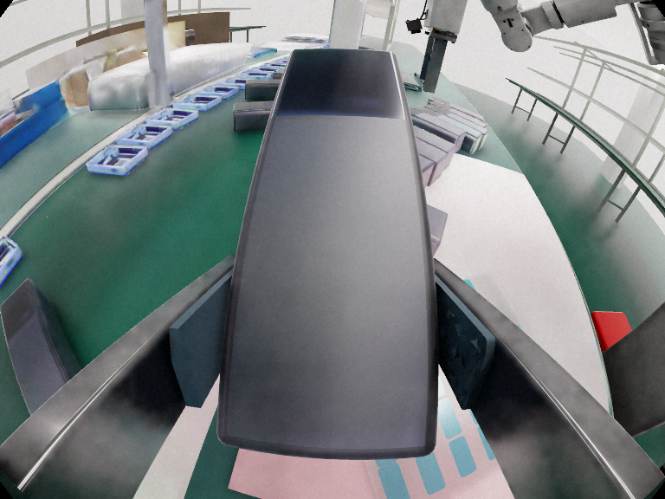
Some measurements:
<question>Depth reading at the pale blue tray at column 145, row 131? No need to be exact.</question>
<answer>Approximately 46 cm.</answer>
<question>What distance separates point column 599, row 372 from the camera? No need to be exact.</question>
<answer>Approximately 20 cm.</answer>
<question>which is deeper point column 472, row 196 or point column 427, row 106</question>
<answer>Point column 427, row 106.</answer>
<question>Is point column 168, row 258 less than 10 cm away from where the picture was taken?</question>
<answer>Nope.</answer>
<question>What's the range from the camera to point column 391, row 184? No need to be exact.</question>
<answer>Approximately 8 cm.</answer>
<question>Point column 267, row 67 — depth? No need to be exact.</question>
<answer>Approximately 89 cm.</answer>
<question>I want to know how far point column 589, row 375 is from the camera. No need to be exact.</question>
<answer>Approximately 20 cm.</answer>
